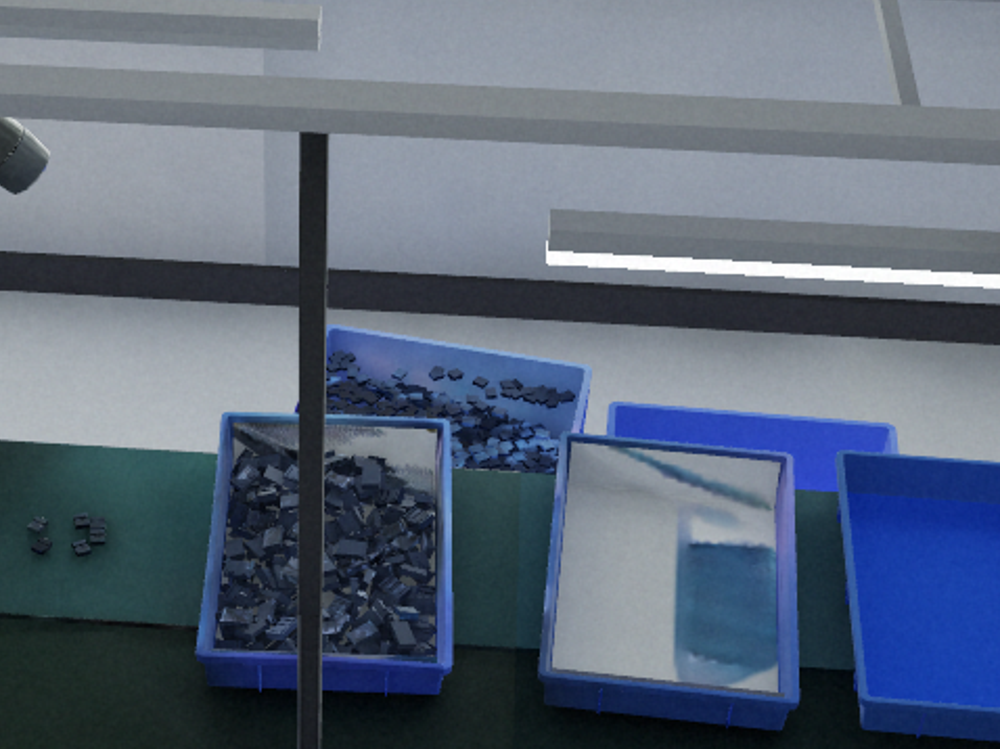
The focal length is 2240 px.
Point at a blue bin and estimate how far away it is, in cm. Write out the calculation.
Position in the image: (632, 524)
Endpoints: (548, 570), (796, 593)
Size in pixels = sqrt((796 - 548)^2 + (593 - 570)^2) = 249 px
True size ≈ 38.5 cm
Distance from the camera = focal length * true size / size in pixels = 2240 * 38.5 / 249 = 346.3 cm
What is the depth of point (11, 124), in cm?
335.5
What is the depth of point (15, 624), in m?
3.57
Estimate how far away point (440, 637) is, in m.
3.48
